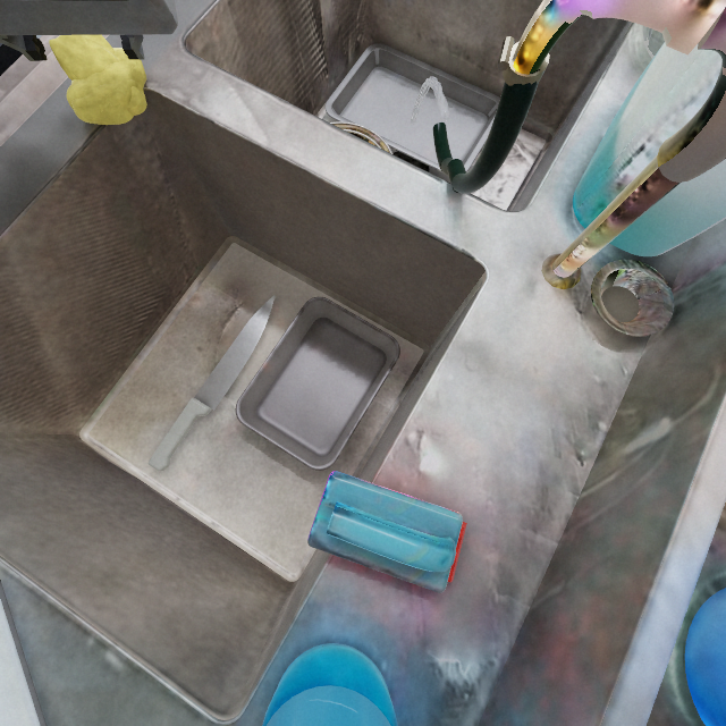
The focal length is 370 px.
(1) distance from camera to the tap at <682, 162> in centimetres? Number only.
Solution: 19.5
(2) The small round grey container at <621, 298>: more than 80cm from the lens or not?
Solution: no
(3) Compute the norm of the vector from the dark green hose at <504, 129> to the point at <180, 152>. Report lengths in centimetres. Number only.
Solution: 46.2
(4) how far behind the dark green hose at <504, 129>, depth-wise, is the knife at <210, 398> in centimetres? Number only.
Solution: 40.0
(5) What's the camera's distance to the gray tray at <353, 360> in centimetres? Number only.
Solution: 65.1
(6) How much distance separates the camera from the point at <534, 55> in centimetres? Number only.
Solution: 18.4
(7) Say the depth of the point at <600, 641>. Report lengths in centimetres. Number only.
Solution: 22.3
(8) distance from camera to the point at <180, 152> in centimetres? Number only.
Solution: 50.7
